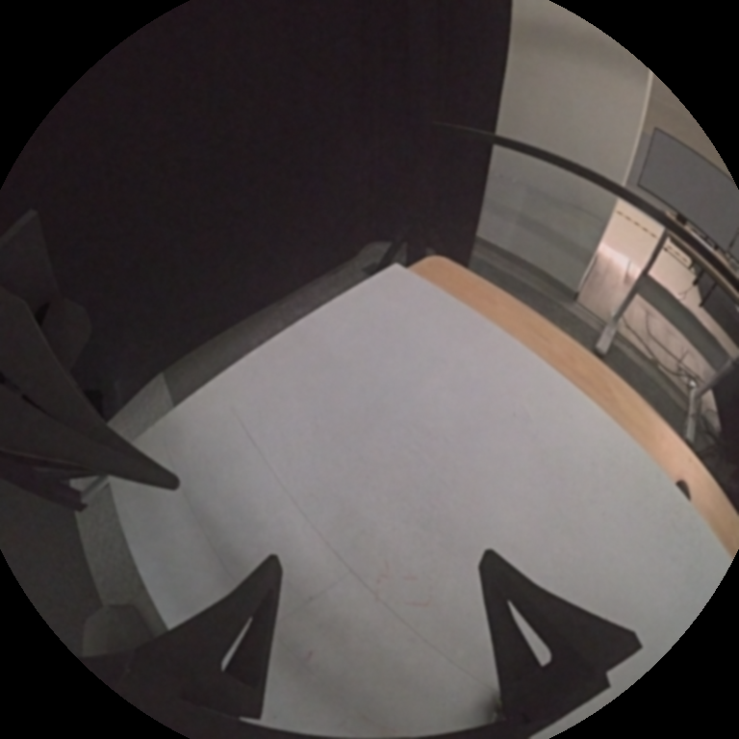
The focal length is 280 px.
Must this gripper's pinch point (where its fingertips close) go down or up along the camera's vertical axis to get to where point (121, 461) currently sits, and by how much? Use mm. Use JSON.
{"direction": "up", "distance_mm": 59}

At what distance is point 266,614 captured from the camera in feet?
0.256

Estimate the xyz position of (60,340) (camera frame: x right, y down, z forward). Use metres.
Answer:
(-0.128, -0.012, 0.066)

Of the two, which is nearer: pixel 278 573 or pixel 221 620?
pixel 221 620

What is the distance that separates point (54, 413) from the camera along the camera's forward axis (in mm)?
40

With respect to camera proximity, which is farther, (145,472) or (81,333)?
(81,333)

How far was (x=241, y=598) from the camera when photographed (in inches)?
2.57

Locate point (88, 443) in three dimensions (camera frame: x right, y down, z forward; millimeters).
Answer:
(-74, 19, 46)

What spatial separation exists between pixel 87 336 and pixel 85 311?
0.016 m

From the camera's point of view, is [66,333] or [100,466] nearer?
[100,466]

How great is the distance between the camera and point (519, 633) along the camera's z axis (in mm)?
65

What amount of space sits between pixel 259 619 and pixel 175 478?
6.9cm

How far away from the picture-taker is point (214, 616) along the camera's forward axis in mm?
53

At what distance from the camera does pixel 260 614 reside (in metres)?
0.078

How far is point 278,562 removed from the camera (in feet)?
0.323

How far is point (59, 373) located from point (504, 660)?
0.175m

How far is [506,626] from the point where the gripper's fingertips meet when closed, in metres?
0.060

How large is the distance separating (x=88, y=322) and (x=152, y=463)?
85mm

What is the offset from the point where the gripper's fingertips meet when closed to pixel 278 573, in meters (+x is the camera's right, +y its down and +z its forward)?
(-0.044, 0.004, -0.004)

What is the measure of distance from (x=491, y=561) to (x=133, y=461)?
130 mm

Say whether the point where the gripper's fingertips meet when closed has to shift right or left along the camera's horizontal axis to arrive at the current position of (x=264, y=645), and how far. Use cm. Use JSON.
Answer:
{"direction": "left", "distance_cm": 4.6}

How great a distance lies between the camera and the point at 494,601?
79mm

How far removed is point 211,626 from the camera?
48 mm

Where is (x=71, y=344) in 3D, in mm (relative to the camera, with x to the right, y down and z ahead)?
(-131, -11, 75)
